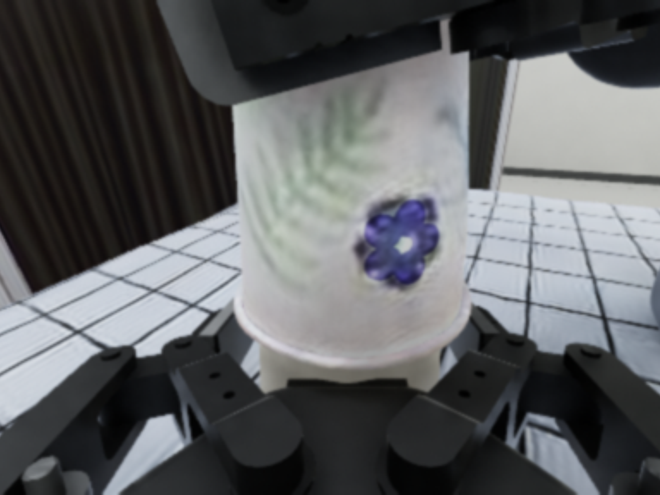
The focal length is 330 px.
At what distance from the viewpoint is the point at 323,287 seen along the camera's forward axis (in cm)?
7.1

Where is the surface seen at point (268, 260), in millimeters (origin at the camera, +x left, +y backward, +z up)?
(14, -76, -3)

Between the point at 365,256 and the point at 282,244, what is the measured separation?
1.8cm

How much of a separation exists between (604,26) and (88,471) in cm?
14.2

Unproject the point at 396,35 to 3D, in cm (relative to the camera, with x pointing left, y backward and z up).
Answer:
(-1.0, -4.8, 3.1)

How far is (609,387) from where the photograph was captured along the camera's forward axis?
75 millimetres

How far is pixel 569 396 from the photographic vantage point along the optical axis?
0.290 feet

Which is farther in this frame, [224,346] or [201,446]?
[224,346]

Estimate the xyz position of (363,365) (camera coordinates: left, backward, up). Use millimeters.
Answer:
(-8, -75, -27)

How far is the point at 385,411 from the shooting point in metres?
0.073

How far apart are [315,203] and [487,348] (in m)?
0.068

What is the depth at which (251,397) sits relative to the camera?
70 millimetres

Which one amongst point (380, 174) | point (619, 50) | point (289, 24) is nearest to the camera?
point (289, 24)

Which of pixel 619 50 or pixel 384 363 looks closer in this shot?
pixel 384 363

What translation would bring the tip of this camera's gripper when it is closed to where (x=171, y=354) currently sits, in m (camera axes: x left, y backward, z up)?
(0.055, 0.054, -0.002)

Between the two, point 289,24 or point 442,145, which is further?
point 442,145

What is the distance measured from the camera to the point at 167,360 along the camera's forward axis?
9.5 cm

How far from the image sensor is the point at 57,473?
0.063m

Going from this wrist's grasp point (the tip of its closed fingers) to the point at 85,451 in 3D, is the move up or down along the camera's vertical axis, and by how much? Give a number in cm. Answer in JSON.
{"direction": "down", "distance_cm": 1.7}

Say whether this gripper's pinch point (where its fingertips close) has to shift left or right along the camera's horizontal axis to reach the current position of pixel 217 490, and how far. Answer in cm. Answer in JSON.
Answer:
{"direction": "left", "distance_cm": 2.8}

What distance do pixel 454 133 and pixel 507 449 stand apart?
0.208 ft

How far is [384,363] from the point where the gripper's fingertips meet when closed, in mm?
77

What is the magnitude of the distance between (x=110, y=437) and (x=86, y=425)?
0.020 metres

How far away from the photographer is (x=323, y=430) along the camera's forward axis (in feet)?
0.224

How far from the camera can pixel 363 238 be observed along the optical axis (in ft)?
0.219

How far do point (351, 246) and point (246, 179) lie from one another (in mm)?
29

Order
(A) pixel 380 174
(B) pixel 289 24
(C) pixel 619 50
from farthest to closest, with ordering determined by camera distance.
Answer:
(C) pixel 619 50
(A) pixel 380 174
(B) pixel 289 24
